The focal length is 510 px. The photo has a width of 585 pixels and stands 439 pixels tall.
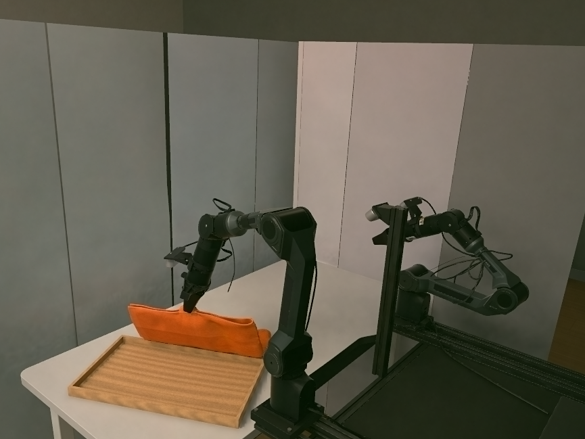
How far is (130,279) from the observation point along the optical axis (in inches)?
66.20

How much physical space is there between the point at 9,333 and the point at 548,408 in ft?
4.580

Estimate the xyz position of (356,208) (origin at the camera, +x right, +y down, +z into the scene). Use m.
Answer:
(0.243, -0.040, 1.968)

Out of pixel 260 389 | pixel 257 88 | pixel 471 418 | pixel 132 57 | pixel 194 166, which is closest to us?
pixel 471 418

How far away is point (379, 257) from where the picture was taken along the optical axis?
195.7cm

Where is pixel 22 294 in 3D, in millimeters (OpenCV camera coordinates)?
(-737, 205, 1356)

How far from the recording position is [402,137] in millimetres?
1805

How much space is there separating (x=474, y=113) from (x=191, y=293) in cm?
107.3

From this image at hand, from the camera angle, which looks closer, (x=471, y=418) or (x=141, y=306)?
(x=471, y=418)

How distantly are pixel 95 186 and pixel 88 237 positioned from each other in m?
0.154

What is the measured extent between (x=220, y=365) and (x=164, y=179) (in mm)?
692

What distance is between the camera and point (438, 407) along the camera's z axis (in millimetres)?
1212

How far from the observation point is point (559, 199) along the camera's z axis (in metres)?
1.624

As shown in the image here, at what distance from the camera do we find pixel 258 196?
6.821ft

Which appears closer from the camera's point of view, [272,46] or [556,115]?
[556,115]

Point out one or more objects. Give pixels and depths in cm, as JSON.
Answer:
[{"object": "orange towel", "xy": [195, 330], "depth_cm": 128.5}, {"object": "wooden tray wall", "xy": [214, 418], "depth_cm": 112.8}]

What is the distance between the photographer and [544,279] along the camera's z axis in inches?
66.87

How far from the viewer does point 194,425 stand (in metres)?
1.126
